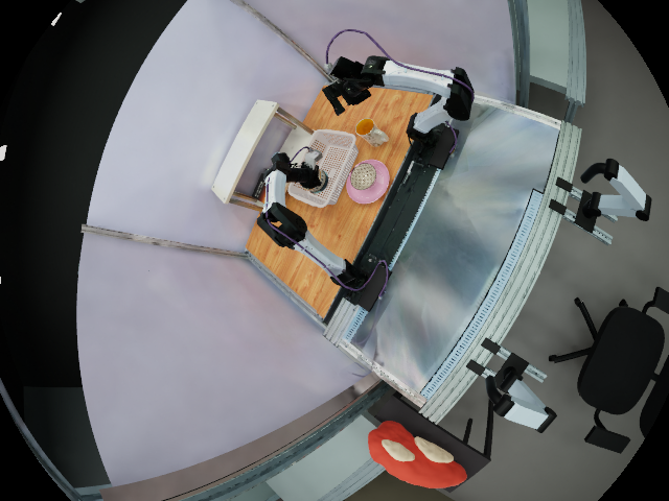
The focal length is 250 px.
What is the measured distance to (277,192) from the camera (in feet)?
2.437

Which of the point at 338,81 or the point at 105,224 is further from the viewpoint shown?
the point at 105,224

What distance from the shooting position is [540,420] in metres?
0.353

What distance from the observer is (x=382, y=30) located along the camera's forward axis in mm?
685

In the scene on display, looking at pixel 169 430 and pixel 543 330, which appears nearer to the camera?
pixel 169 430

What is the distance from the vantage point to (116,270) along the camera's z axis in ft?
2.165

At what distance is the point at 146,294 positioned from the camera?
2.196 ft

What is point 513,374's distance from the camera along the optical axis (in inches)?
21.21

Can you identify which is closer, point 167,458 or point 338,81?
point 167,458

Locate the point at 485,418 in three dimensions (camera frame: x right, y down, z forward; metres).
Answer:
(0.991, 1.100, 1.173)

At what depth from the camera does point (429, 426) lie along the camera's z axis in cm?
78.0

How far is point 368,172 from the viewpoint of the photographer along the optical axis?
1004 mm

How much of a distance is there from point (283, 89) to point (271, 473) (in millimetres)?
1616

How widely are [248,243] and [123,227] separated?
739 millimetres

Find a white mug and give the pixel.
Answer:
[368, 129]

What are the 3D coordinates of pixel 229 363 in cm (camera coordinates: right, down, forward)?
(-30.1, 32.4, 62.3)

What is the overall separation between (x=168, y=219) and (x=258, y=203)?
1.651ft

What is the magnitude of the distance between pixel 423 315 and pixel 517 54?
1.060 metres

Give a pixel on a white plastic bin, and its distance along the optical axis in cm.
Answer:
(305, 194), 118.4 cm

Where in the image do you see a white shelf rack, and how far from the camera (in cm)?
[238,158], 101.8 cm
